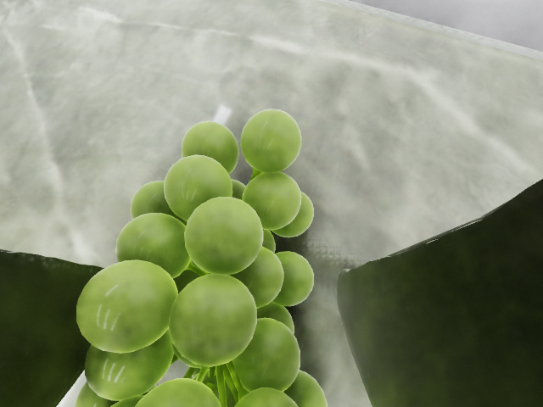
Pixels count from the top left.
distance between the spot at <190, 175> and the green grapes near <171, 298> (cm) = 3.0
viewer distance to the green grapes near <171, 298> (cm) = 6.1
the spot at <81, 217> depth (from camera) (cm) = 12.6
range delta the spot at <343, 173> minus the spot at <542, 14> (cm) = -2.8
